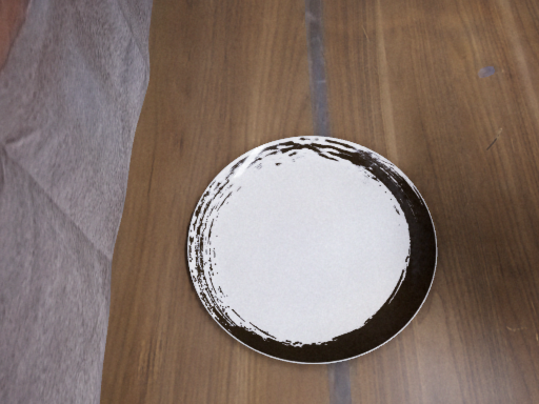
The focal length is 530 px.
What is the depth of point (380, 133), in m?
0.64
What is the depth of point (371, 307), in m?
0.53
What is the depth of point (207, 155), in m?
0.64
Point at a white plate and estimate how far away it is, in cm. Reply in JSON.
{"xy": [275, 284], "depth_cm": 54.9}
